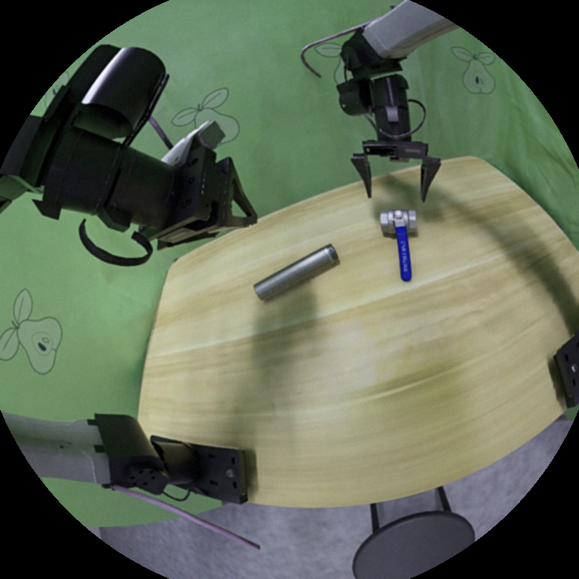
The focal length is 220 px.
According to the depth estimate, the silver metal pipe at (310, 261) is 34.7 centimeters from the camera.
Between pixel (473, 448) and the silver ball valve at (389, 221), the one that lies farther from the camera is the silver ball valve at (389, 221).
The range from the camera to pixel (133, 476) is 11.6 centimeters.
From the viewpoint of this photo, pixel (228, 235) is 55.9 centimeters away.
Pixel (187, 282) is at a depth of 52.3 centimeters.
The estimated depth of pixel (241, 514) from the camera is 66.2 centimeters.
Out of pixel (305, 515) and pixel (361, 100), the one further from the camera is pixel (305, 515).
